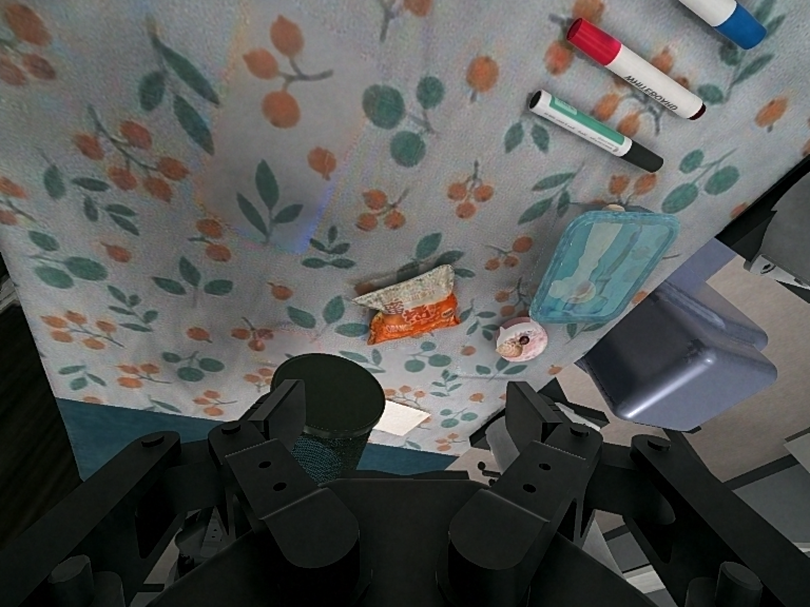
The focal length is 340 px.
Input: left or right of the jaws: the pink round container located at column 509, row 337
Output: right
Input: To aim straight at the red capped pen located at column 659, row 92, how far up or down in the gripper's own frame should the gripper travel? (Unit: inches) Digits only. Use signs: + is down.
Output: -7.5
Input: What's the approach distance from the fingertips to the clear plastic box located at column 544, row 258? (Unit: inches) Digits only.
Output: 9.3
